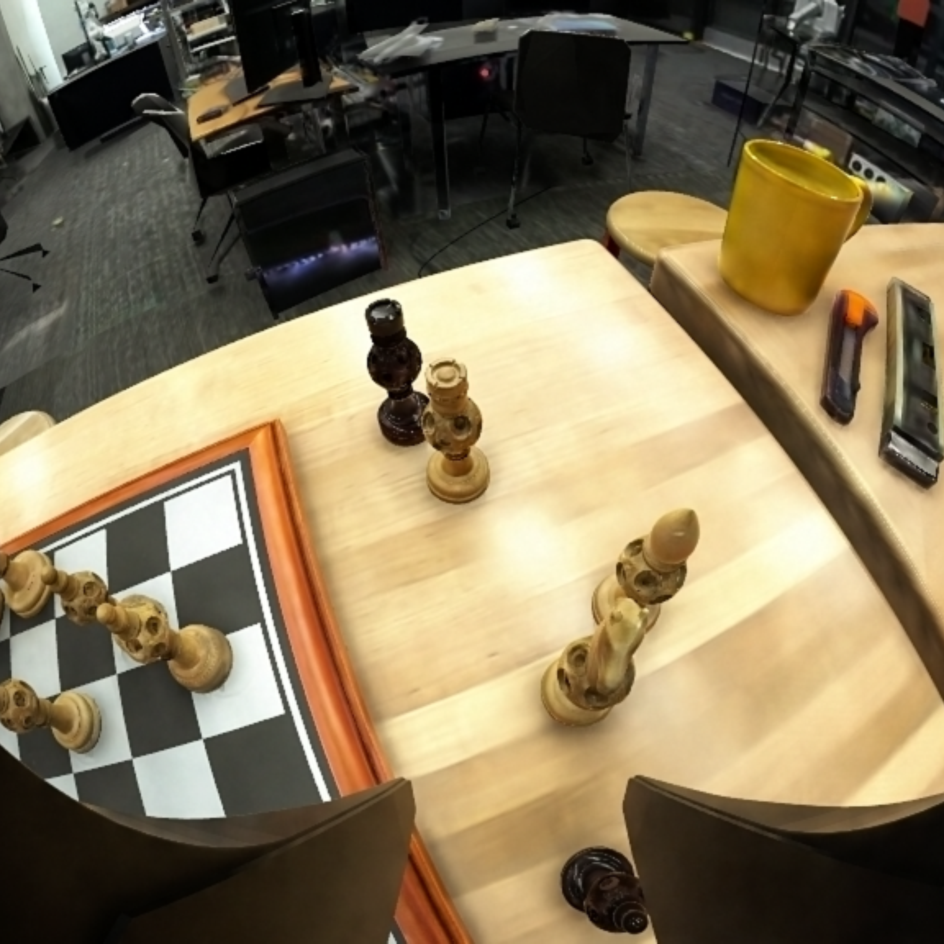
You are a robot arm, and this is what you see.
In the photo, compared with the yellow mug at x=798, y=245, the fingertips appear lower.
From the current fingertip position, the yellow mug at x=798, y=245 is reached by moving 181 millimeters to the right, 156 millimeters up and 225 millimeters forward.
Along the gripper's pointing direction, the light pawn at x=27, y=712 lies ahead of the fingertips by 15 millimeters.
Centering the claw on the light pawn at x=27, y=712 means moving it 183 millimeters to the left and 25 millimeters down.
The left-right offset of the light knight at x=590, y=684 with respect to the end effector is 22 millimeters to the right.
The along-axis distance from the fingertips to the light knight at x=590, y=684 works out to 46 millimeters.
